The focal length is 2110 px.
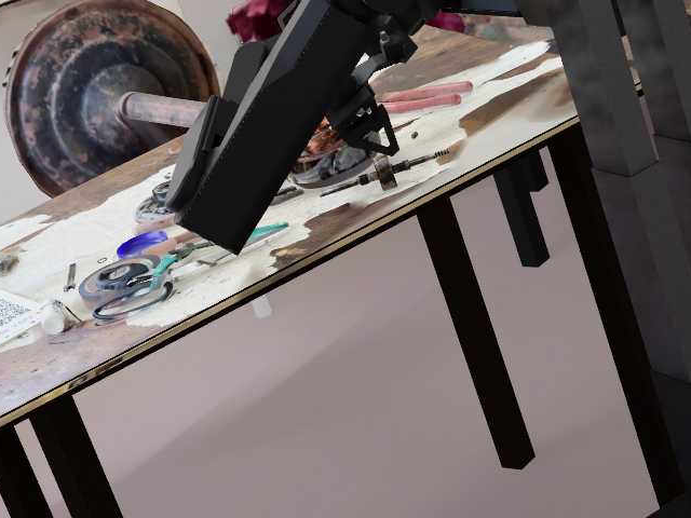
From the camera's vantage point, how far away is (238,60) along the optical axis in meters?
2.653

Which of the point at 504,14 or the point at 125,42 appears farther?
the point at 125,42

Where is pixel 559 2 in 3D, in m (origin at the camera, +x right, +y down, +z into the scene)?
(0.239, -0.286, 2.351)

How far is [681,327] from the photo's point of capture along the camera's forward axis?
8.093 ft

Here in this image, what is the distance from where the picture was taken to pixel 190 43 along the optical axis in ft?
12.499

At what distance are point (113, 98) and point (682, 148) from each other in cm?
147.4

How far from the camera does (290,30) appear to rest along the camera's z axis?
7.789ft

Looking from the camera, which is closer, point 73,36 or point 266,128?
point 266,128

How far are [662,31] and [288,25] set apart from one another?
424 millimetres

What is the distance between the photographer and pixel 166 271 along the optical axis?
9.037ft

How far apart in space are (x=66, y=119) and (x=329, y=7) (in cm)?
142.9

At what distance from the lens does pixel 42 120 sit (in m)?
3.685

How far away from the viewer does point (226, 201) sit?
2439 mm

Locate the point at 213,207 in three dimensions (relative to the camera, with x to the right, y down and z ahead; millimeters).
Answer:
(-153, -59, 2442)

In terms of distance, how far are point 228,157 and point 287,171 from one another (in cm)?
7.4

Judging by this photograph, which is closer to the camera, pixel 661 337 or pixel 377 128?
pixel 661 337

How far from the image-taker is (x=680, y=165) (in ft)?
8.100

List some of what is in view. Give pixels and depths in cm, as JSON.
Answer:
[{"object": "red handled pliers", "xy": [419, 99], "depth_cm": 307.8}, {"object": "rotor shaft", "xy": [383, 175], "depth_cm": 279.8}, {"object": "white capacitor", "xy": [51, 316], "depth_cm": 272.6}, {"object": "teal handled wire cutter", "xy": [164, 264], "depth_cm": 274.6}]
